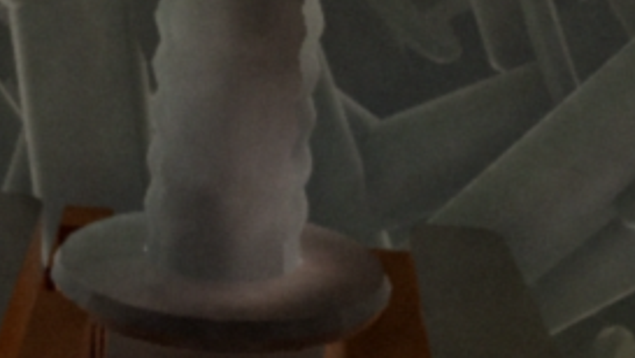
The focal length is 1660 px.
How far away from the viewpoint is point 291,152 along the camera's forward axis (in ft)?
0.197

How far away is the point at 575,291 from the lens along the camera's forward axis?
7.4 cm

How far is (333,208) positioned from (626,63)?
0.053 feet

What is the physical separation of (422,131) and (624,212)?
1.2cm

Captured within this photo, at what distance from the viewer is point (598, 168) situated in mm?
69

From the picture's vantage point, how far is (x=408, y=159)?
0.078 metres

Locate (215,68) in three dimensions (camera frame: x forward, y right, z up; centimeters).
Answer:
(5.8, -0.4, 0.4)

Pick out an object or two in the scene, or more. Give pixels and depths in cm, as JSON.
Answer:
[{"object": "bolt", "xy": [257, 310], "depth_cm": 5.8}]

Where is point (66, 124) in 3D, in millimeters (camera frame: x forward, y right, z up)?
(68, -10, 2)

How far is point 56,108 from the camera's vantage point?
6.7 cm

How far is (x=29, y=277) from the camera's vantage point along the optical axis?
0.065 m

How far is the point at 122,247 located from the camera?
0.063 meters

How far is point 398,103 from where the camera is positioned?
9.3 centimetres
